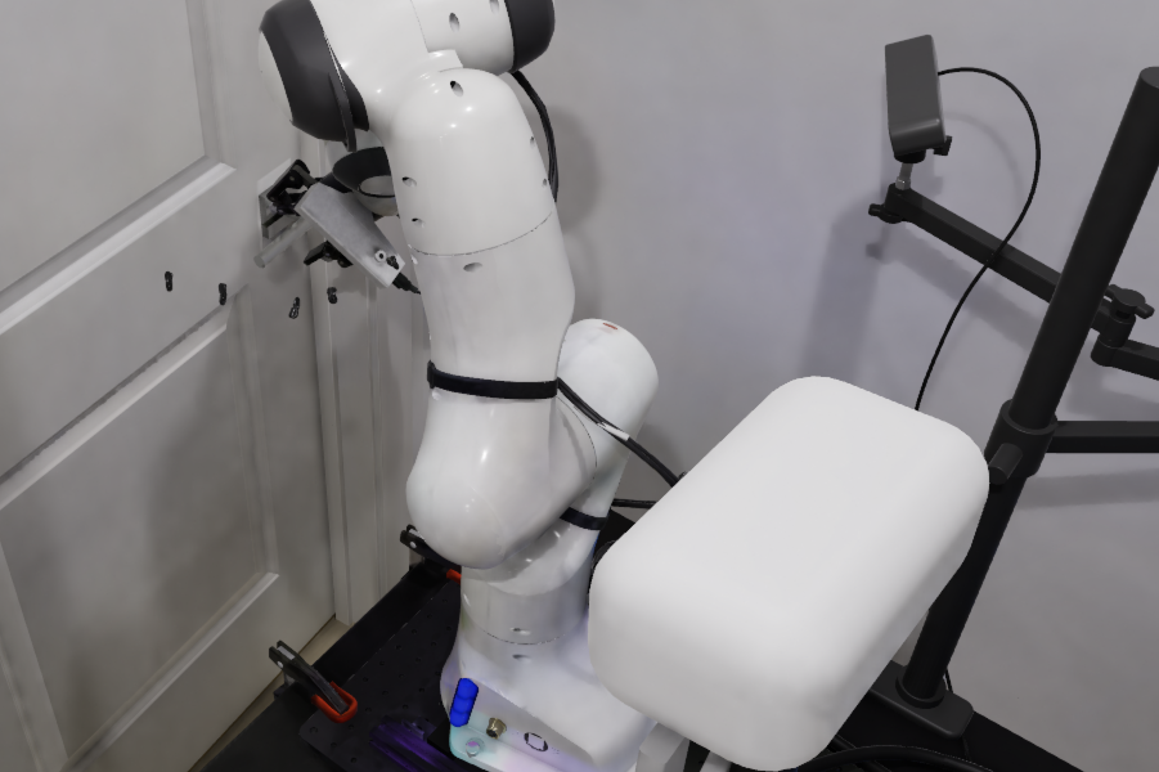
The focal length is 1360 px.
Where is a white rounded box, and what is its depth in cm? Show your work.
Pixel: (821, 466)
Edges: (638, 753), (900, 404)
Span in the image = sqrt((900 - 638)^2 + (753 - 404)^2) = 436 px
Physical span ≈ 18.2 cm
Depth = focal length * physical span / span in the image = 1360 * 18.2 / 436 = 56.8 cm
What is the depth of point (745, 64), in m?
1.50
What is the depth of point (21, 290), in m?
1.47
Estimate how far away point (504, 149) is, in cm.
91.2
